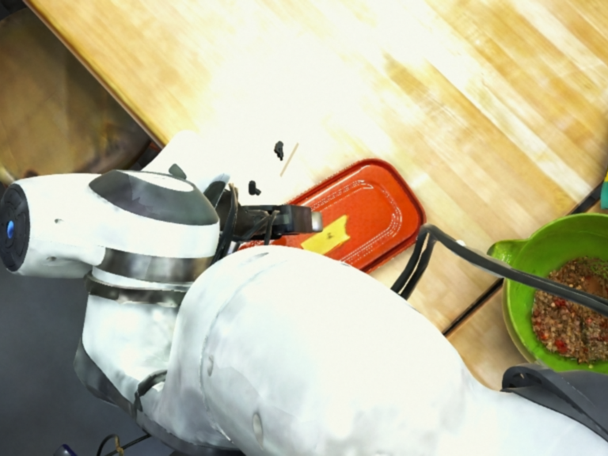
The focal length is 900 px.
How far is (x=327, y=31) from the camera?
1.109 m

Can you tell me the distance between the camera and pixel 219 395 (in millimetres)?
426

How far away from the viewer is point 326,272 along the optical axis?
43.3 centimetres

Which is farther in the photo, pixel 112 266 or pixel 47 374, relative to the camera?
pixel 47 374

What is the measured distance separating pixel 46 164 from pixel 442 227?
2.179 feet

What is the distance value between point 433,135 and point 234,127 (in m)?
0.237

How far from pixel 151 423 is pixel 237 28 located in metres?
0.650

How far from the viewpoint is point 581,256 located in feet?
3.346

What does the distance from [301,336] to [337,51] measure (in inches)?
29.89

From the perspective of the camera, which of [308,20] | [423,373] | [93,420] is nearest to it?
[423,373]

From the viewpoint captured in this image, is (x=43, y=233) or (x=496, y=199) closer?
(x=43, y=233)

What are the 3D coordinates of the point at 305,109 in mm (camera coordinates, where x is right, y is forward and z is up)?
(1, 1078, 142)

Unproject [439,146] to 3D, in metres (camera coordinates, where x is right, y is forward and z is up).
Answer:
(0.161, 1.072, 0.096)

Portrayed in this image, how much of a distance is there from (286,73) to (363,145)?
13.0 cm

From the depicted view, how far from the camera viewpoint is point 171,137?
1061mm

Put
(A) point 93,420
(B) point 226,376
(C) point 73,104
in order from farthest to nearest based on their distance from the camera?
1. (A) point 93,420
2. (C) point 73,104
3. (B) point 226,376

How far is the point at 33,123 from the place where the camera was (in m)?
1.402

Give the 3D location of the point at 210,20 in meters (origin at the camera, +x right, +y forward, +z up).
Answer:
(-0.115, 1.106, 0.256)

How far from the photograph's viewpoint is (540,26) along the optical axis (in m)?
1.122

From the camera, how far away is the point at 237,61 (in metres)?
1.092

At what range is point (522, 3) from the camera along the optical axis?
1130 mm

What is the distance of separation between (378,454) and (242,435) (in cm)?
7.5
